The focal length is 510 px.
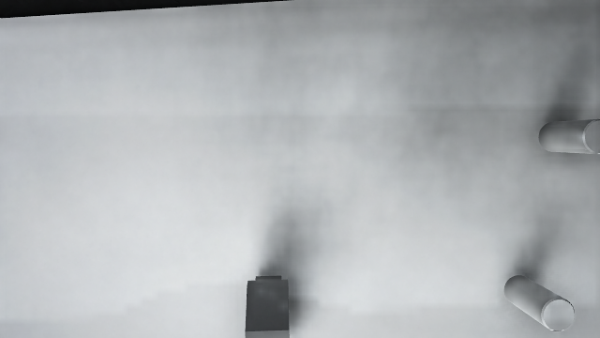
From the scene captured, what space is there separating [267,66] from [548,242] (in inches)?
3.33

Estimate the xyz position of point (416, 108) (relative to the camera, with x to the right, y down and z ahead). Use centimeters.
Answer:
(2.9, -1.5, 12.9)

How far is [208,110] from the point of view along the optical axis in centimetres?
12.6

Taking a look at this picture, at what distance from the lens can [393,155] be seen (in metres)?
0.129

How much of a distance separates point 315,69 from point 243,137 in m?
0.025

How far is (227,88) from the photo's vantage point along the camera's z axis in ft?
0.414

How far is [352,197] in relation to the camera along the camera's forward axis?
0.129 metres

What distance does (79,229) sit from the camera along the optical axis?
0.127m

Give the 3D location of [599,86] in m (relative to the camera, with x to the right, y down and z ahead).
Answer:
(0.076, -0.021, 0.130)

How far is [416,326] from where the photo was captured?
132mm

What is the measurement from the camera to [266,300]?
0.368 feet

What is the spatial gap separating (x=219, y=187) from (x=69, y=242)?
39 mm

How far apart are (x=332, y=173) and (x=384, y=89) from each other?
2.4 cm

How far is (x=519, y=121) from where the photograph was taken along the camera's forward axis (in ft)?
0.426

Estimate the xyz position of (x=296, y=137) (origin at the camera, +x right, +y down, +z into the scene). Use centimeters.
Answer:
(-0.1, -0.8, 12.8)

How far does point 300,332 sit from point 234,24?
78 mm

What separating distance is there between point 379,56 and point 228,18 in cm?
3.8

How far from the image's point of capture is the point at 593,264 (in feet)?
0.436
